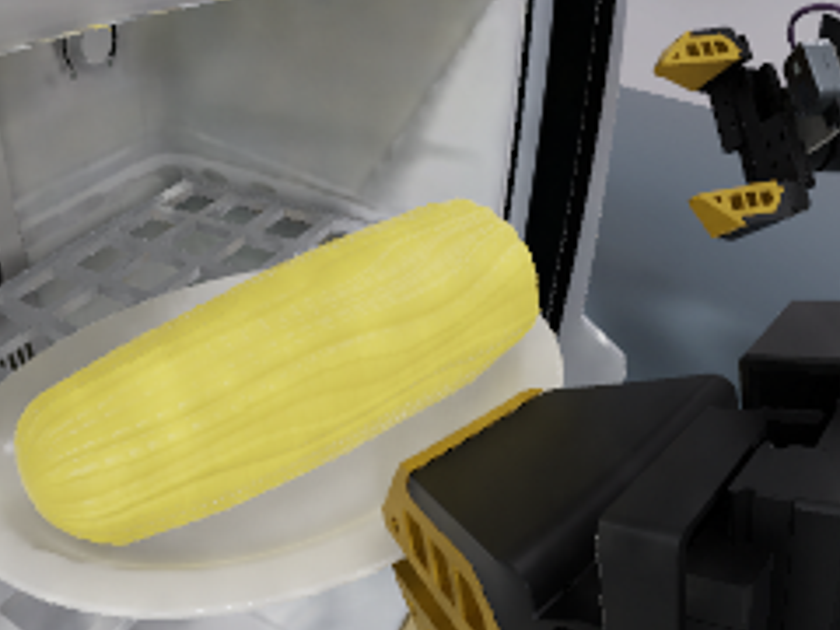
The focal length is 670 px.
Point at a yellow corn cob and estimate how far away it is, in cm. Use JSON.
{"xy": [309, 393], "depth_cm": 15.0}
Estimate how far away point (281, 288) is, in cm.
16.3
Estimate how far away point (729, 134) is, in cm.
44.2
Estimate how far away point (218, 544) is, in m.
0.147
